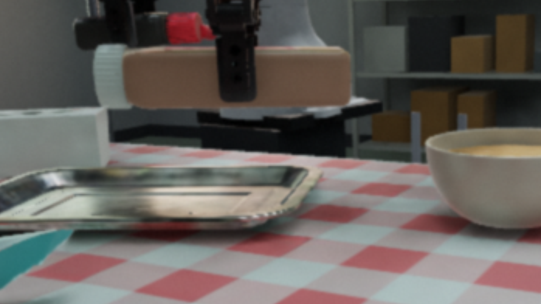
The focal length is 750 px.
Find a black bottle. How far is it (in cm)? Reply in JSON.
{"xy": [151, 28], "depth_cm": 62.9}
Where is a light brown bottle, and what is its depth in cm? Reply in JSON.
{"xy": [296, 75], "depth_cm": 45.7}
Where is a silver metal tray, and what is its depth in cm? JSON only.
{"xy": [30, 193], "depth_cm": 60.8}
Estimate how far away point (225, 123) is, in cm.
100.6
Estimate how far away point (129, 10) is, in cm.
61.8
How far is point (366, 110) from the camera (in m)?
1.069
